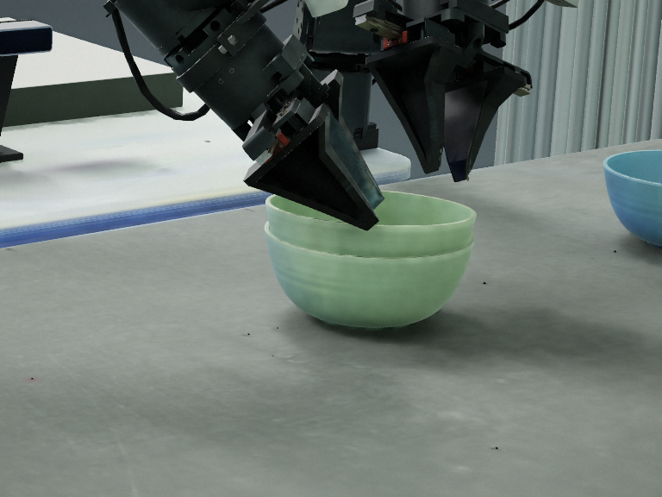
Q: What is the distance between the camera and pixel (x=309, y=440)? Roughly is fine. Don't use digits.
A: One hundred twenty centimetres.
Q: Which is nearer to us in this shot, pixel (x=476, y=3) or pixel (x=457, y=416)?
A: Pixel (x=457, y=416).
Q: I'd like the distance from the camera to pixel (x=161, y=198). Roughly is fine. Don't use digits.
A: One hundred seventy-three centimetres.
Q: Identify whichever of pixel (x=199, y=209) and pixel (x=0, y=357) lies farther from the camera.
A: Pixel (x=199, y=209).
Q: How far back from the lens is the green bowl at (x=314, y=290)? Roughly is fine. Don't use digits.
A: One hundred thirty-eight centimetres.
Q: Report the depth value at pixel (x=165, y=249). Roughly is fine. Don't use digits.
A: One hundred fifty-eight centimetres.
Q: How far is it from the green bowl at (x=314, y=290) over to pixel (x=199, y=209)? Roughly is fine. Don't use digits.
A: Thirty-eight centimetres.
